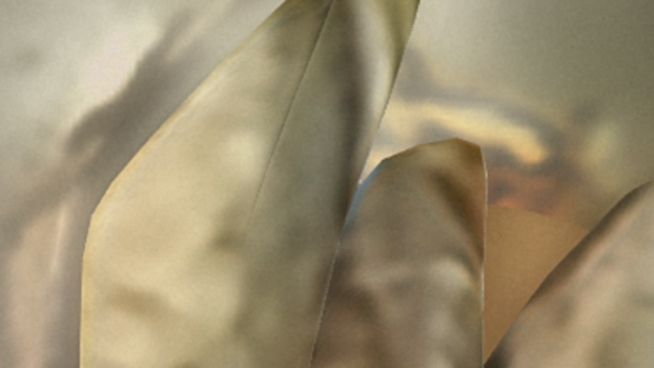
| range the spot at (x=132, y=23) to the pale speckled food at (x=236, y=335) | 6.0 cm |
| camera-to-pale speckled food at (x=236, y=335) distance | 11.3 cm |
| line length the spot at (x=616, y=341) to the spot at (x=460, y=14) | 6.0 cm |
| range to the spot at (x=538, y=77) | 13.6 cm |
